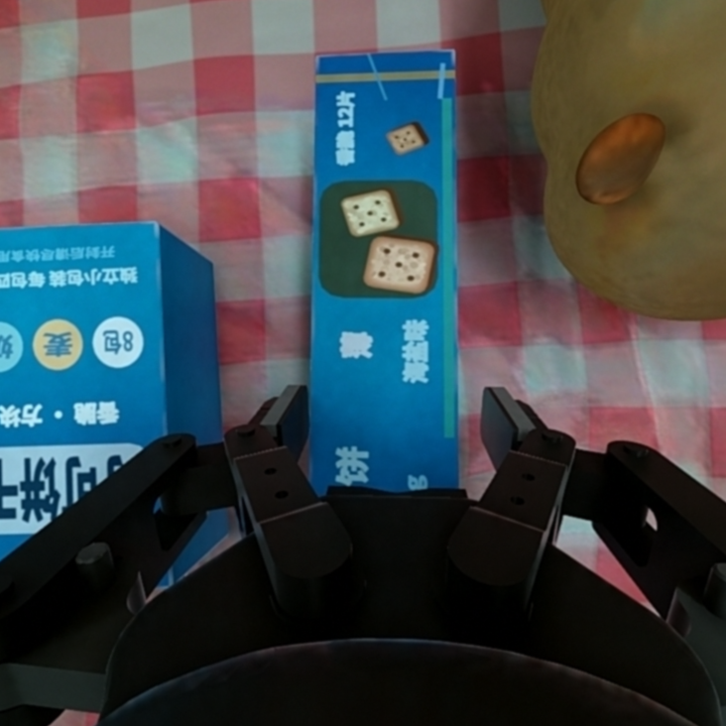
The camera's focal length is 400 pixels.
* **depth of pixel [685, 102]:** 0.097 metres.
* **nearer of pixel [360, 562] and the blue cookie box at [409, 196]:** Pixel [360, 562].
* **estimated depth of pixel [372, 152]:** 0.146 metres.
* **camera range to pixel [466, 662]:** 0.027 metres.
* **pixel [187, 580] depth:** 0.065 metres.
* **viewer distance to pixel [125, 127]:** 0.204 metres.
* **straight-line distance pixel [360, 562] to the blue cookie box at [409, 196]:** 0.122 metres.
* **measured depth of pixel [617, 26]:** 0.105 metres.
